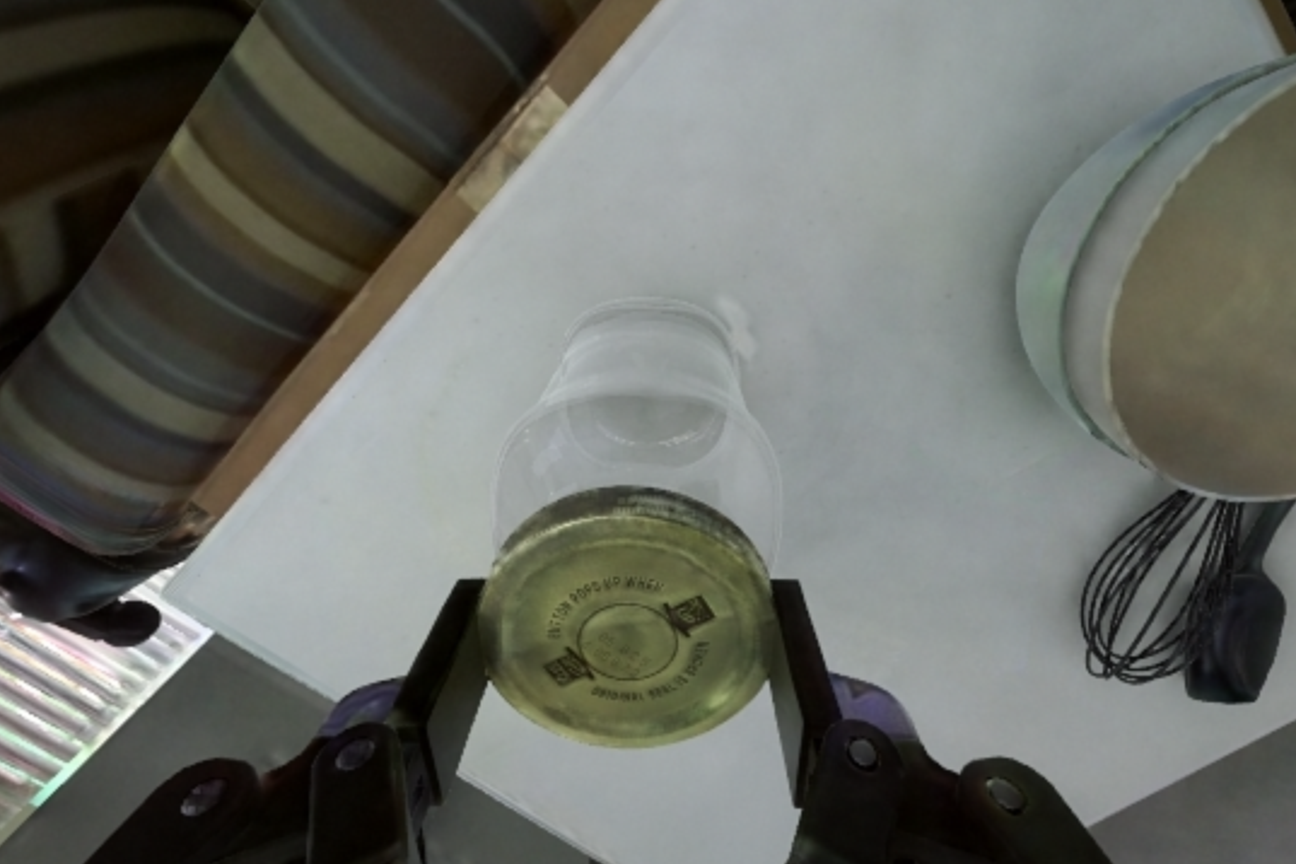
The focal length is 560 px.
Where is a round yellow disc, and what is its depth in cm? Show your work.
Location: (660, 631)
Edges: (477, 616), (774, 616)
Span in pixels = 774 - 477 = 297 px
Real span ≈ 6.2 cm
Depth = focal length * real span / span in pixels = 560 * 6.2 / 297 = 11.7 cm
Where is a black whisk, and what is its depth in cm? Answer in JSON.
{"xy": [1181, 495], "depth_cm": 29.5}
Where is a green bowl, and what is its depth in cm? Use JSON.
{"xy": [1089, 187], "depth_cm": 19.7}
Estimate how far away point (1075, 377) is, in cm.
20.5
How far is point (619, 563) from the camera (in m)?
0.11
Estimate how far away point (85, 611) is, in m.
0.60
